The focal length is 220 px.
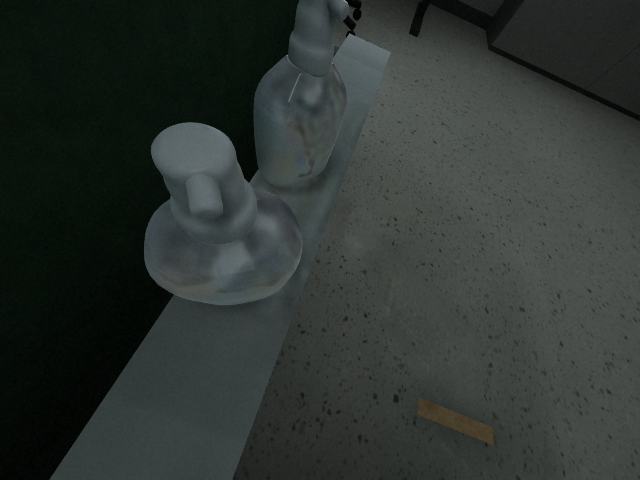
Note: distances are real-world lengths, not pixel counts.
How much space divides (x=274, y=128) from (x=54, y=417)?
11.58 inches

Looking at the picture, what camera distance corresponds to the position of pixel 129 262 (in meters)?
0.19

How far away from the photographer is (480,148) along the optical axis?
1171 millimetres

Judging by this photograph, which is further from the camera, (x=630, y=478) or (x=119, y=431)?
(x=630, y=478)

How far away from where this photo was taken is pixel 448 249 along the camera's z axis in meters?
0.82

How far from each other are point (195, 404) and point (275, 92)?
229 millimetres

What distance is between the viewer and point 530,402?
63.5 centimetres

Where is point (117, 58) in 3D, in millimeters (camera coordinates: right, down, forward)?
(-112, -101, 121)

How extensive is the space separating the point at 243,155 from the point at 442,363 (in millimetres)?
733

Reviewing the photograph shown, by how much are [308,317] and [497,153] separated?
134.3 centimetres

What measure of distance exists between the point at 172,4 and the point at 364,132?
982 millimetres

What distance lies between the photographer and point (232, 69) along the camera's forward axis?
0.22 meters

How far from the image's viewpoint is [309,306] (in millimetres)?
613

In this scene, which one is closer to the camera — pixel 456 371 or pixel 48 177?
pixel 48 177

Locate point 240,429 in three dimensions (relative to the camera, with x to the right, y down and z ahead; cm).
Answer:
(-5.4, 12.9, 14.9)

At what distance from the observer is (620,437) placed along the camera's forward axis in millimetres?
650

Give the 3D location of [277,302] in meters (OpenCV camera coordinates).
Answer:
(-0.037, 0.054, 0.190)

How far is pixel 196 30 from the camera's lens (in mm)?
163

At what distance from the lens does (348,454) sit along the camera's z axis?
0.49m

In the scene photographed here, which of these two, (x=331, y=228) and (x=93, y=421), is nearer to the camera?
(x=93, y=421)

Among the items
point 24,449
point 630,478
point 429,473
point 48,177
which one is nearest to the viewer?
point 48,177

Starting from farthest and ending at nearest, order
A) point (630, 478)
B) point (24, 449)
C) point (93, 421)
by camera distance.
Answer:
point (630, 478) → point (24, 449) → point (93, 421)

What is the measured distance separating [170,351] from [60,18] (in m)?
0.19
